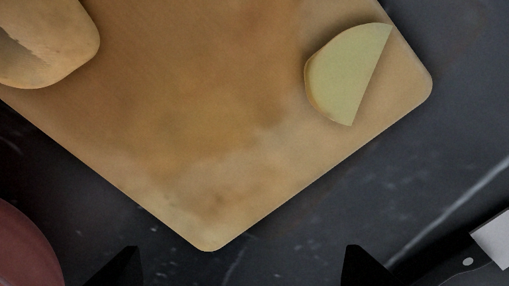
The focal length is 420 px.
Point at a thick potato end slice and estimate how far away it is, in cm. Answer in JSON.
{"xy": [334, 74], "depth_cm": 19.1}
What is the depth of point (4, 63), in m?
0.17
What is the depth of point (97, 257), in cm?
26.7
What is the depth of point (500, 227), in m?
0.26
